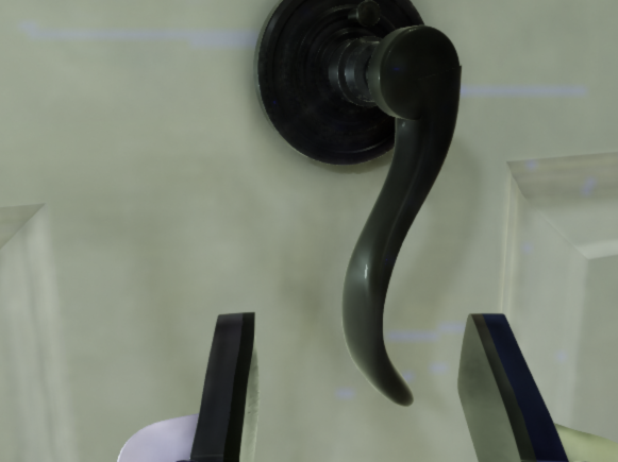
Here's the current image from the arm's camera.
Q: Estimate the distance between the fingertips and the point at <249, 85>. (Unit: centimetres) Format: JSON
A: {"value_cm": 10.5}
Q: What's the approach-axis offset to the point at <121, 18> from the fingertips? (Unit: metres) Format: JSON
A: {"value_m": 0.088}
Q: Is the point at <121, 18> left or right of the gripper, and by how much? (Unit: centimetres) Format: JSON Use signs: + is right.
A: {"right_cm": -6.8}
